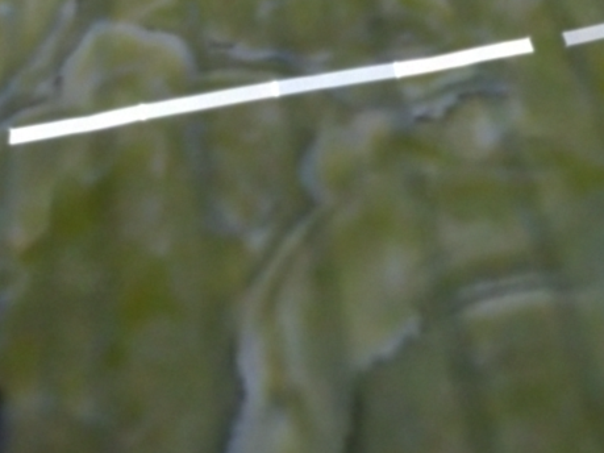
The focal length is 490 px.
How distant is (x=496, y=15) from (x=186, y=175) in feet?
0.490

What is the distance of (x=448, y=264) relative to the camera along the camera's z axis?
0.177 meters

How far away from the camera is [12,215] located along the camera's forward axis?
0.206m

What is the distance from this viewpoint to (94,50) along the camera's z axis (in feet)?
0.728

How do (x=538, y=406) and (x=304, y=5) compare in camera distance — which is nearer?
(x=538, y=406)

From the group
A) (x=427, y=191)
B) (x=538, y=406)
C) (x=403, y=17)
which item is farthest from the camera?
(x=403, y=17)

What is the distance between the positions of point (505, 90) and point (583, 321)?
93 mm

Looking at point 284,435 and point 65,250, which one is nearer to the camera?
point 284,435

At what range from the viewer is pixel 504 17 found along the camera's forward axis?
0.650 feet

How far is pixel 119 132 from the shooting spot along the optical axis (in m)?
0.209

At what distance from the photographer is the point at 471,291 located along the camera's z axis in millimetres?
173

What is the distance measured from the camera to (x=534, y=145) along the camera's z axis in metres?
0.182

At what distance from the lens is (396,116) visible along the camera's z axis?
7.62 inches

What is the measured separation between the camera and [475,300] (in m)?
0.172

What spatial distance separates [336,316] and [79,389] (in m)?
0.091

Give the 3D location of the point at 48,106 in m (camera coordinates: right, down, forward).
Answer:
(-0.107, -0.052, 0.218)

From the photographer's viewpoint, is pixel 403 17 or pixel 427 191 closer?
pixel 427 191

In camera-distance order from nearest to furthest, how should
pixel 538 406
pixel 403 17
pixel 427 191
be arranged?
pixel 538 406 → pixel 427 191 → pixel 403 17

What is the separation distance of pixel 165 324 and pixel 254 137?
0.077 metres

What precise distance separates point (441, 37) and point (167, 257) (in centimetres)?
14.4

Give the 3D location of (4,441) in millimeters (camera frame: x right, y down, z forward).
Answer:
(-97, 70, 185)

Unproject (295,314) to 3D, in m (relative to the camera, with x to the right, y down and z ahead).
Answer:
(-0.002, 0.030, 0.181)

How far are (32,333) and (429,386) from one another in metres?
0.141
